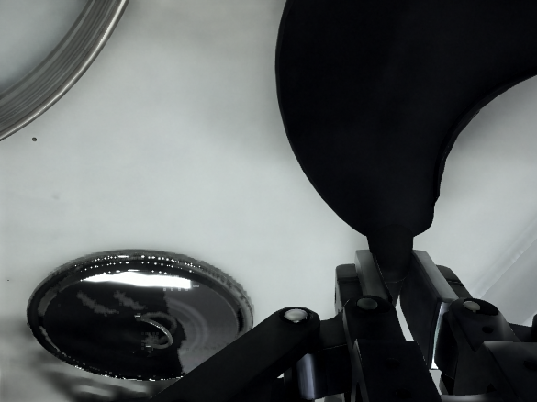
1. distance from camera to the small metal lid near [181, 316]?
0.22 metres
2. Is the small metal lid near [181, 316] left or right of the robot hand?
Left
3. For alignment with the small metal lid near [181, 316], how much vertical motion in the tool frame does the gripper need?
0.04 metres down
